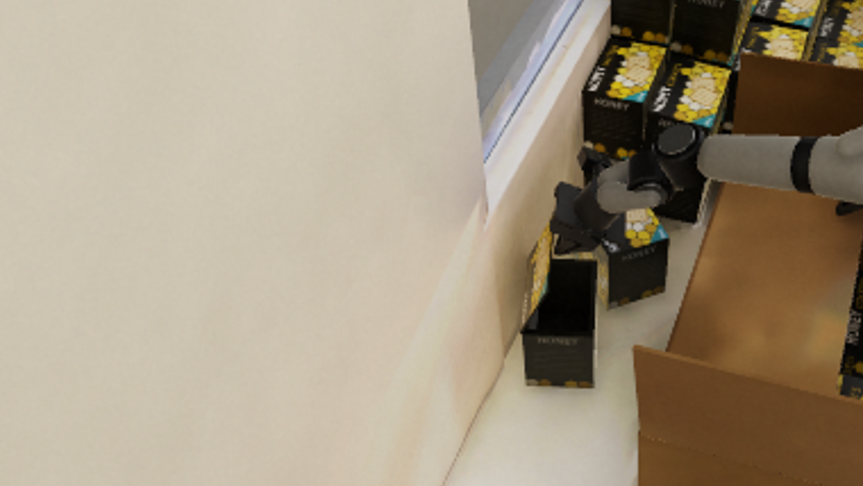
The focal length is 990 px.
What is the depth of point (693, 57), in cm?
161.0
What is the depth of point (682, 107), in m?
1.528
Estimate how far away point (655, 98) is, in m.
1.541
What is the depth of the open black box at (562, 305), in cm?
145.2
